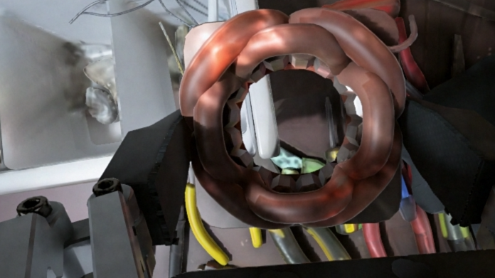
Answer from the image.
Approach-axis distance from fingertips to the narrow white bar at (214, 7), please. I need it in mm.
Close to 127 mm.

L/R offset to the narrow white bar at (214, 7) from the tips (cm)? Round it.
4 cm to the left to line up with the narrow white bar at (214, 7).

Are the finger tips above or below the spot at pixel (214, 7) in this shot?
The finger tips appear below the spot at pixel (214, 7) in the shot.

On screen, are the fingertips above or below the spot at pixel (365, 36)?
The fingertips appear below the spot at pixel (365, 36) in the picture.

